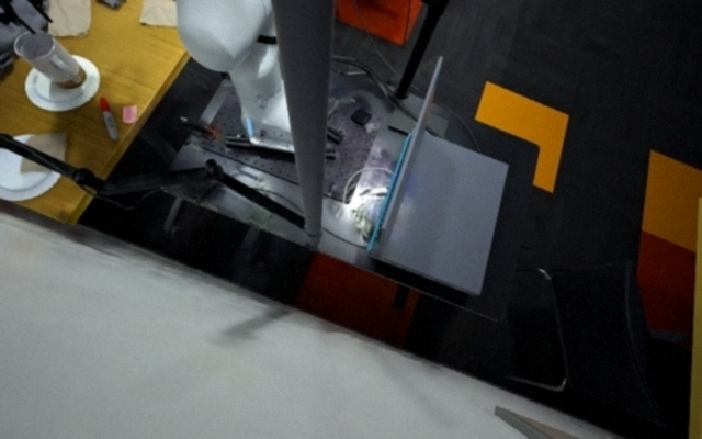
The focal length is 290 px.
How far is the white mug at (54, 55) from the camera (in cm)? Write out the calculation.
Real span ~ 8.5 cm
Edges: (39, 71), (63, 47)
Apparent span = sqrt((63 - 39)**2 + (71 - 47)**2) = 34 px
Depth = focal length * real span / apparent span = 290 * 8.5 / 34 = 72.5 cm
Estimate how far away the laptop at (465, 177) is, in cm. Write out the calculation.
Real span ~ 29.1 cm
Edges: (402, 156), (503, 191)
Apparent span = sqrt((503 - 402)**2 + (191 - 156)**2) = 107 px
Depth = focal length * real span / apparent span = 290 * 29.1 / 107 = 78.9 cm
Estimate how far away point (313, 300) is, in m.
1.528
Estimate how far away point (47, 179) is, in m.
0.766
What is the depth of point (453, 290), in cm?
80.8
